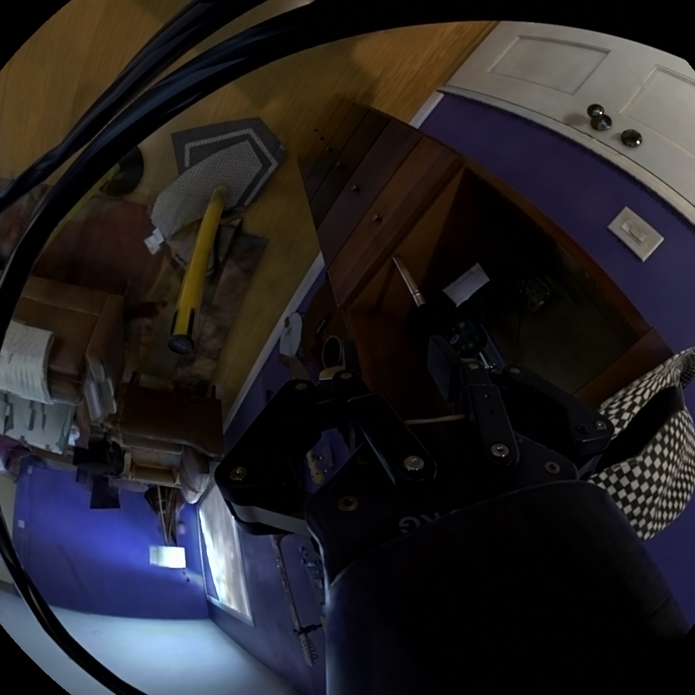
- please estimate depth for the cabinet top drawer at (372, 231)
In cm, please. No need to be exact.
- approximately 53 cm
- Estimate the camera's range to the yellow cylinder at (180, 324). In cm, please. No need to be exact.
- approximately 68 cm
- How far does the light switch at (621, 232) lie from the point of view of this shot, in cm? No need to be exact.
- approximately 45 cm
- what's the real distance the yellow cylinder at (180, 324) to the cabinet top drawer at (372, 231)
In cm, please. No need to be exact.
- approximately 51 cm
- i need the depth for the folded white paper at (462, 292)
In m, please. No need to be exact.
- approximately 0.61 m
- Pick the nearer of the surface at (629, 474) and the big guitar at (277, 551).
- the surface at (629, 474)
